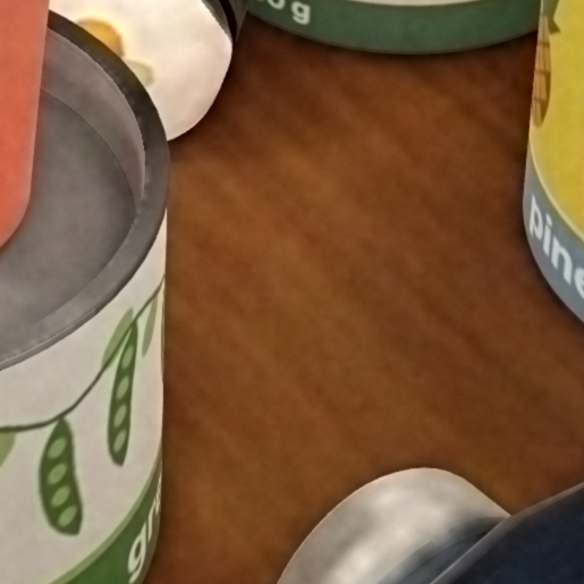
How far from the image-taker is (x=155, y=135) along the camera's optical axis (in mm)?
389

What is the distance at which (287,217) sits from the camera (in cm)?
46.0

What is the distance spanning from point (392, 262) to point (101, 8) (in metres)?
0.048

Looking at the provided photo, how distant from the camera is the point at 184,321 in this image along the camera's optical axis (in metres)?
0.446

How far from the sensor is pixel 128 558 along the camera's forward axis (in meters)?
0.406

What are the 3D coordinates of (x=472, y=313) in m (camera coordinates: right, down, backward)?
(0.022, 0.003, -0.448)

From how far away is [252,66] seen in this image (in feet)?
1.577

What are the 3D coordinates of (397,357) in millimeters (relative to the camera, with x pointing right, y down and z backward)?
(13, 8, -442)

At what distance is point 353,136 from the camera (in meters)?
0.471

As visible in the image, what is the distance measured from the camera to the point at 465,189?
0.464m

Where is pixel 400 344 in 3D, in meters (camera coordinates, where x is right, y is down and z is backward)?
(0.013, 0.006, -0.444)

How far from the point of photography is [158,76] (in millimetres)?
457

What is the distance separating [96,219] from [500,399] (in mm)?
67

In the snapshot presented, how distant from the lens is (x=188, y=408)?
43.5 centimetres
